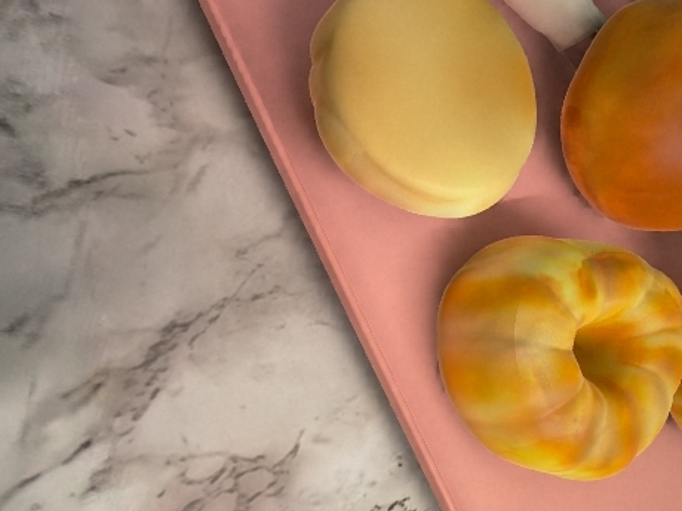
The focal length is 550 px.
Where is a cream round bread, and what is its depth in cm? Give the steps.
Location: (409, 33)
Edge pixels: (309, 91), (534, 91)
Apparent size = 534 - 309 = 225 px
True size: about 7.3 cm
Depth = focal length * true size / apparent size = 550 * 7.3 / 225 = 17.8 cm
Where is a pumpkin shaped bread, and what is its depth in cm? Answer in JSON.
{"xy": [567, 399], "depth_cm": 18.4}
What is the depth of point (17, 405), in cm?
16.0
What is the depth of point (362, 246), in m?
0.203
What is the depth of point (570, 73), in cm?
25.1
